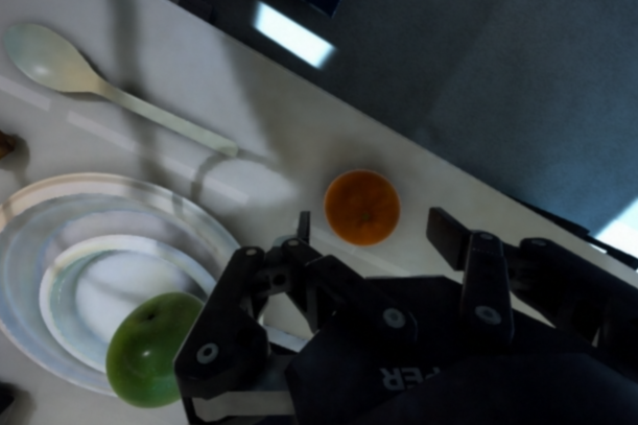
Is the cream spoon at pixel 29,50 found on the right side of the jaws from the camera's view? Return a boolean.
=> False
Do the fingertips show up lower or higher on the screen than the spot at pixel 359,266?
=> The fingertips are higher in the 2D image.
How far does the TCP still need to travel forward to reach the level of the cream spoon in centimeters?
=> 2.7 cm forward.
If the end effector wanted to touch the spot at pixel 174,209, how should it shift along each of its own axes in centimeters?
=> Roughly 13.3 cm to the left, 0.2 cm up and 1.1 cm forward.
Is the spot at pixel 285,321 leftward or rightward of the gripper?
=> Easy: left.
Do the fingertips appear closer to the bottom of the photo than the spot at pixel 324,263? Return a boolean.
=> False.
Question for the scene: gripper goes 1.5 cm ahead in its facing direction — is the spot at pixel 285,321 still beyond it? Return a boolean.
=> True
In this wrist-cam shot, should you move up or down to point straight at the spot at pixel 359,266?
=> Move down in the image.
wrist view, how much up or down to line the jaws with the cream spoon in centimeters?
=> The cream spoon is 10.4 cm up.
